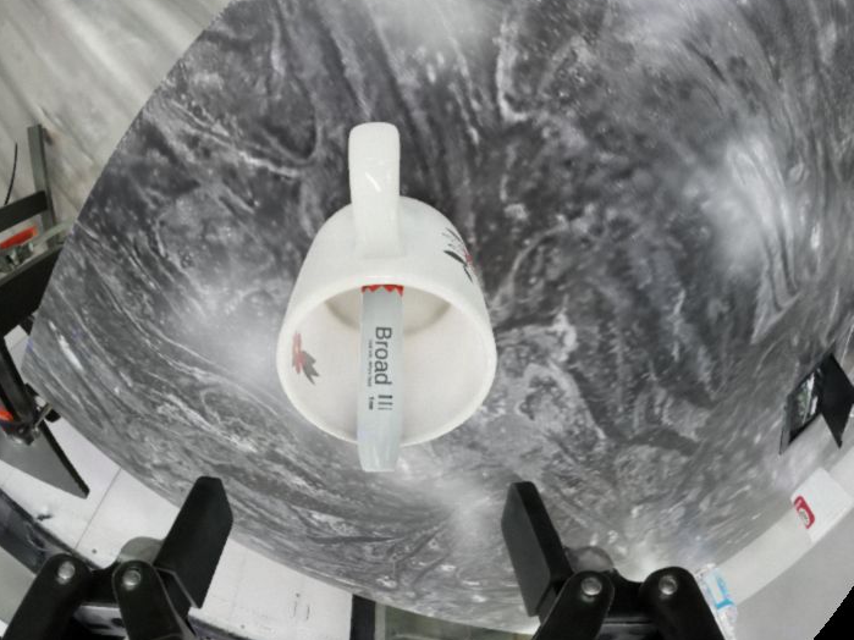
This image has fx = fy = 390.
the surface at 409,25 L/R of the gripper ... Right
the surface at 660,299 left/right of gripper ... Right
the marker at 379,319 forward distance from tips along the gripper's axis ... 7.5 centimetres
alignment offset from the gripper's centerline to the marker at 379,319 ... 0.3 centimetres right, 3.1 centimetres up
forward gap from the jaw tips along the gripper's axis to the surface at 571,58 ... 11.4 centimetres
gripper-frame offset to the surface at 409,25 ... 2.0 centimetres right, 18.5 centimetres up, 11.3 centimetres forward
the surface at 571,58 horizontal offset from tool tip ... 11.7 centimetres right
